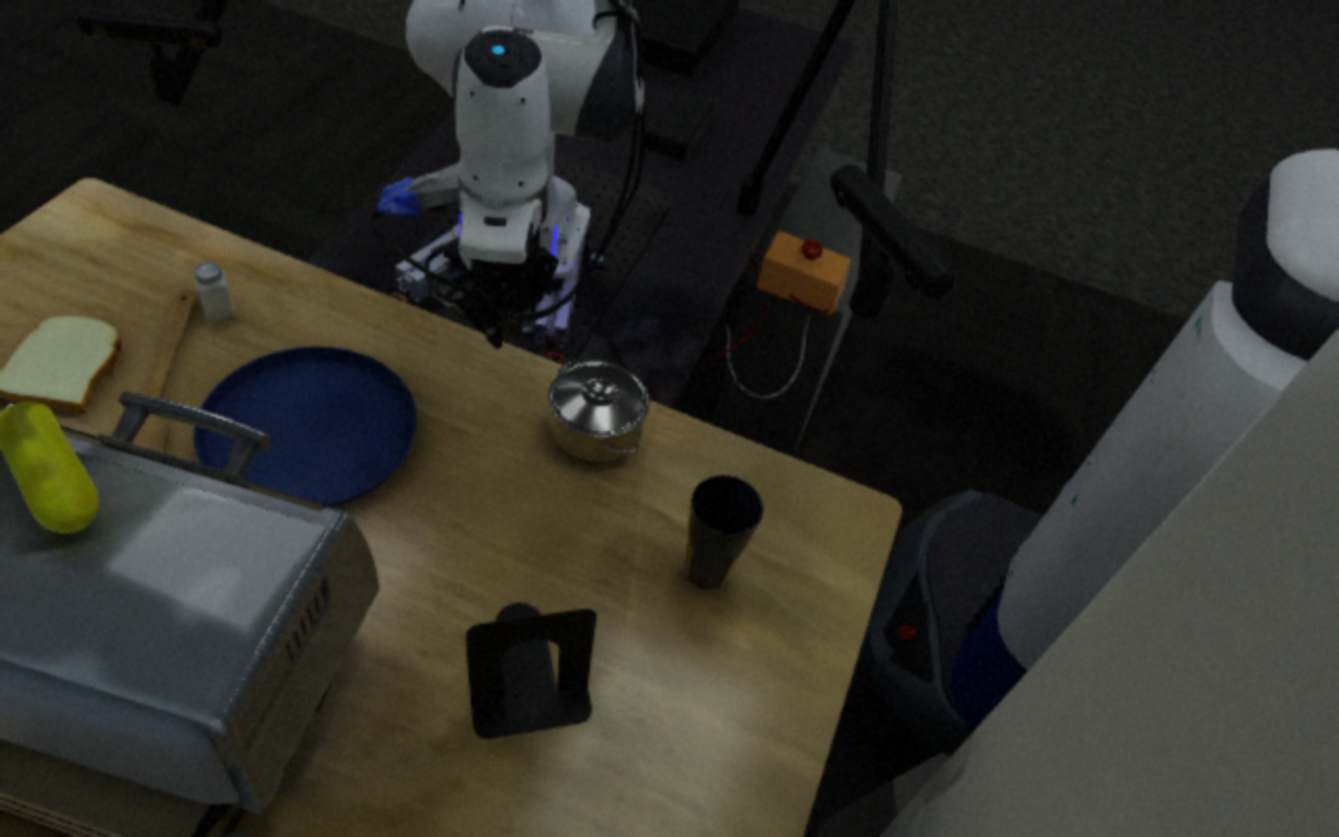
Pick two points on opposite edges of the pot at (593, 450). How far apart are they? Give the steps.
Real size ≈ 10.6 cm
Edge pixels: (552, 434), (640, 440)
Size in pixels = √((640 − 552)² + (440 − 434)²) = 88 px
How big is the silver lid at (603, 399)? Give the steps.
Real size ≈ 12.0 cm
Edge pixels: (548, 399), (648, 399)
Size in pixels = 648 − 548 = 100 px
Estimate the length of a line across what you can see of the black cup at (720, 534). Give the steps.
Real size ≈ 6.8 cm
Edge pixels: (688, 518), (746, 547)
Size in pixels = √((746 − 688)² + (547 − 518)²) = 65 px
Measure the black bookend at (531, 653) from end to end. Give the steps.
Real size ≈ 13.5 cm
Edge pixels: (531, 606), (531, 731)
Size in pixels = 731 − 606 = 125 px
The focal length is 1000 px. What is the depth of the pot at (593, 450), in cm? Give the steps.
Distance from the camera = focal length × real size / size in pixels = 1000 × 10.6 / 88 = 120.5 cm
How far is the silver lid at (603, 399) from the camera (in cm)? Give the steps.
Distance from the camera = focal length × real size / size in pixels = 1000 × 12.0 / 100 = 120.0 cm
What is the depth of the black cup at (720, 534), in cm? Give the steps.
Distance from the camera = focal length × real size / size in pixels = 1000 × 6.8 / 65 = 104.6 cm
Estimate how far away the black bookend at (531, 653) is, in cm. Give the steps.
Distance from the camera = focal length × real size / size in pixels = 1000 × 13.5 / 125 = 108.0 cm
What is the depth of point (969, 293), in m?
2.815
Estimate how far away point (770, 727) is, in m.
1.018
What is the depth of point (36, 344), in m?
1.179
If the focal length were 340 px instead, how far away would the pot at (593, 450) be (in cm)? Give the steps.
Distance from the camera = focal length × real size / size in pixels = 340 × 10.6 / 88 = 41.0 cm
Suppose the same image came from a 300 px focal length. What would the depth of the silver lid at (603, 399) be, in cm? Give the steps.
Distance from the camera = focal length × real size / size in pixels = 300 × 12.0 / 100 = 36.0 cm
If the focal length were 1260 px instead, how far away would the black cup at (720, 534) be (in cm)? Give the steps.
Distance from the camera = focal length × real size / size in pixels = 1260 × 6.8 / 65 = 131.8 cm
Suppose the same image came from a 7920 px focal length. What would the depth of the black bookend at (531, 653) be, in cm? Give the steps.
Distance from the camera = focal length × real size / size in pixels = 7920 × 13.5 / 125 = 855.4 cm
